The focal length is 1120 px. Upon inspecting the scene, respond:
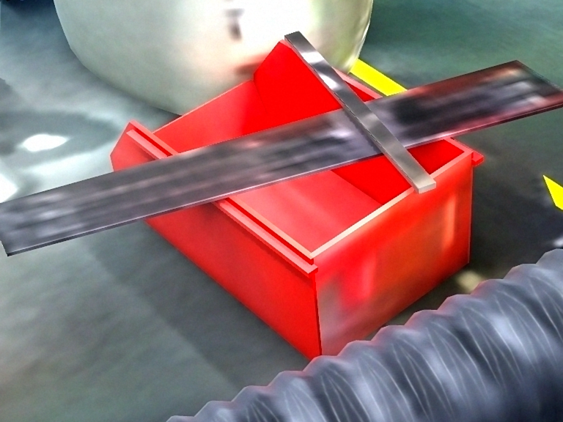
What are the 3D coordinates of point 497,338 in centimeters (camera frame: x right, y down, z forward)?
(9.4, 5.6, 48.7)

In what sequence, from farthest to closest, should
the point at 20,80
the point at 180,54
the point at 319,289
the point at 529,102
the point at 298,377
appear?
the point at 20,80, the point at 180,54, the point at 529,102, the point at 319,289, the point at 298,377

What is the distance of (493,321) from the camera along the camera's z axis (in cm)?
49.1

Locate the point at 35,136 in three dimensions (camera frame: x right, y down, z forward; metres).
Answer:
(-0.163, -0.049, 0.744)

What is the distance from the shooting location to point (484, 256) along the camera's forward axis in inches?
24.63

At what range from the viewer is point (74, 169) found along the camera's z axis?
714mm

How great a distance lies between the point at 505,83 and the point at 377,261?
0.128 m

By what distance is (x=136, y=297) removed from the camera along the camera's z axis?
625 millimetres

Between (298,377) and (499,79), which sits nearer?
(298,377)

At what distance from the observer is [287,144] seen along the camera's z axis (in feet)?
1.914

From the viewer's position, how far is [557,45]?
0.771 m

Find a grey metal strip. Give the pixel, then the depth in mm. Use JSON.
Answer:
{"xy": [421, 176], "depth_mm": 547}

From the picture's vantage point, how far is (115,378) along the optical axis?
1.911 feet

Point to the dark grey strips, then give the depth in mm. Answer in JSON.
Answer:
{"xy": [119, 190], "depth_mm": 568}

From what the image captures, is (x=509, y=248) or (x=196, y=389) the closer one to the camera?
(x=196, y=389)

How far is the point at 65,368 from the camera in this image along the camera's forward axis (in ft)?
1.937

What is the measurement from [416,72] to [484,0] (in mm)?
102

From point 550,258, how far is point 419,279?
0.297ft

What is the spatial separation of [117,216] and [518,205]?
242mm
